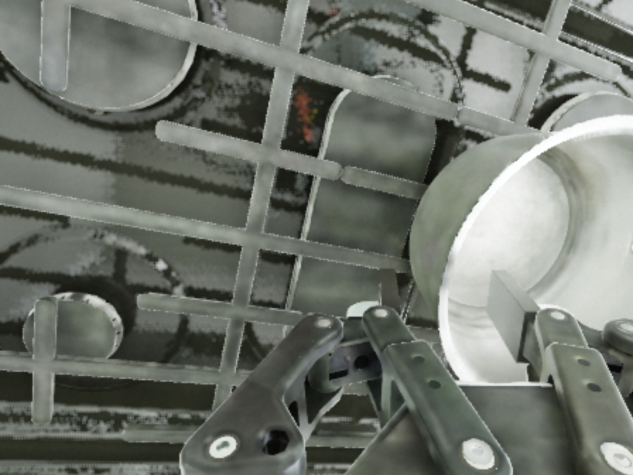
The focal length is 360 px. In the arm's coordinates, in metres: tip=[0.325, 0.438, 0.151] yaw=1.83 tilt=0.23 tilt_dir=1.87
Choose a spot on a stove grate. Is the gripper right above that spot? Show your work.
Stove grate: at (503, 30)
Where the gripper would land: (379, 223)
Error right in the image ≈ 0.062 m
Error up in the image ≈ 0.121 m
Image right, in the arm's axes = (cos(yaw), sin(yaw)) = (cos(1.83), sin(1.83)) = (-0.256, 0.967)
Image up, in the arm's axes = (-sin(yaw), cos(yaw)) = (-0.967, -0.256)
Move = error right × image right + error up × image up = 0.062 × (-0.256, 0.967) + 0.121 × (-0.967, -0.256) = (-0.133, 0.029) m
Target = tip + move = (0.325, 0.438) + (-0.133, 0.029) = (0.192, 0.467) m
Length of the move = √((-0.133)² + 0.029²) = 0.136 m
Lined up (within 0.02 m)? 0.136 ≥ 0.02, so no
